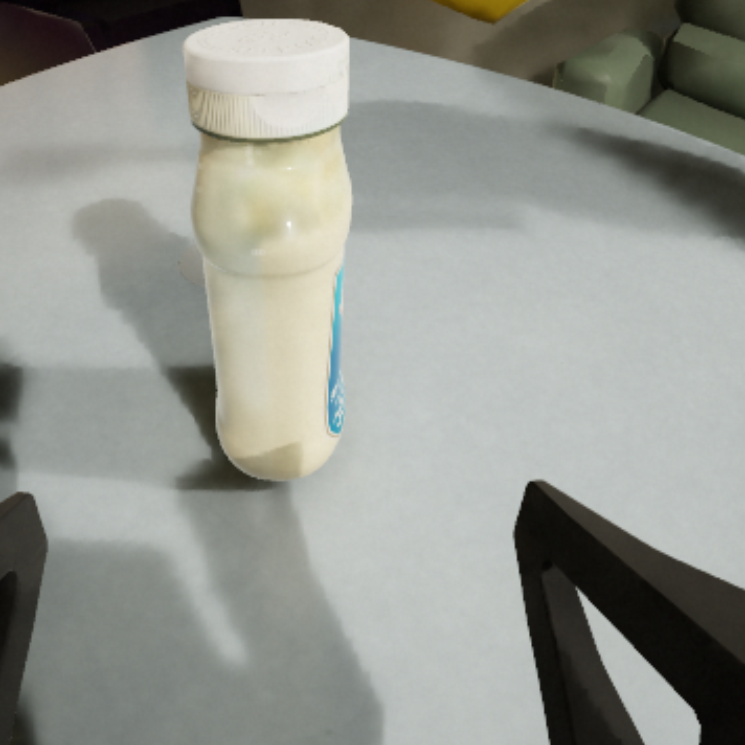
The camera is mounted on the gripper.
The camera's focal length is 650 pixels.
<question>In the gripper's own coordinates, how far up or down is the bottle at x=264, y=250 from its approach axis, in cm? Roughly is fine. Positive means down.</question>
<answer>-3</answer>
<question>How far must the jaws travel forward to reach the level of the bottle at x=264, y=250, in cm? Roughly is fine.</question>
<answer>6</answer>
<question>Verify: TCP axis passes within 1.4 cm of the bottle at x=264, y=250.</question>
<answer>no</answer>
